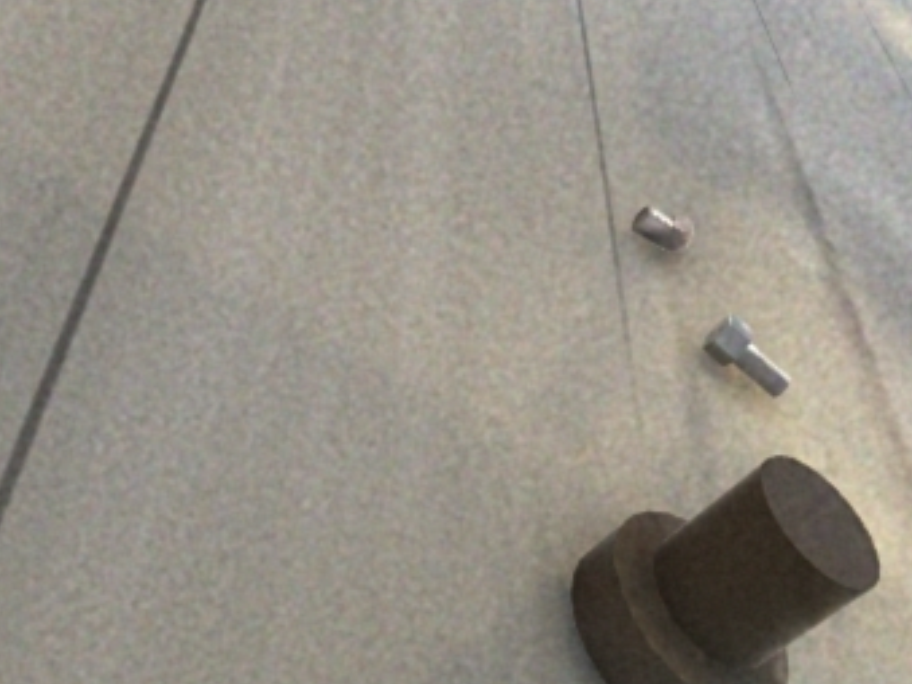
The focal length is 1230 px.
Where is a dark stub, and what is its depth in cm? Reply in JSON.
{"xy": [681, 626], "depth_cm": 20.3}
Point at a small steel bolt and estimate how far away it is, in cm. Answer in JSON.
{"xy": [730, 343], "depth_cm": 30.1}
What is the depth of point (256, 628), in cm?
17.2
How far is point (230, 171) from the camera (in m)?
0.240
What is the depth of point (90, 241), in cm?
20.3
